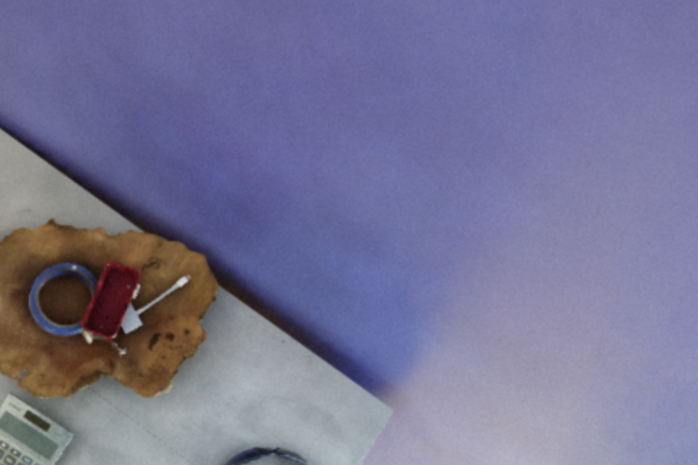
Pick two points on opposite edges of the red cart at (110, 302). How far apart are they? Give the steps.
Actual span: about 10.8 cm
Opposite edges: (103, 340), (118, 263)
Apparent span = sqrt((118 - 103)^2 + (340 - 263)^2) = 78 px
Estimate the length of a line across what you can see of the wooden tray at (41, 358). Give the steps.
Actual span: about 22.1 cm
Opposite edges: (81, 389), (105, 229)
Apparent span = sqrt((105 - 81)^2 + (389 - 229)^2) = 162 px
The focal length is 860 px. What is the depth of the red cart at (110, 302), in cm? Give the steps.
Depth = focal length * actual span / apparent span = 860 * 10.8 / 78 = 119.1 cm
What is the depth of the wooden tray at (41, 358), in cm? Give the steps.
Depth = focal length * actual span / apparent span = 860 * 22.1 / 162 = 117.3 cm
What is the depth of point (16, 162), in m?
1.234
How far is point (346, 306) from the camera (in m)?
1.069
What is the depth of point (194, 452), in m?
1.126
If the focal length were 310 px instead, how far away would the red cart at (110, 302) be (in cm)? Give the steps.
Depth = focal length * actual span / apparent span = 310 * 10.8 / 78 = 42.9 cm
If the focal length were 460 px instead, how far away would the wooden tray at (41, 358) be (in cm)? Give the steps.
Depth = focal length * actual span / apparent span = 460 * 22.1 / 162 = 62.8 cm
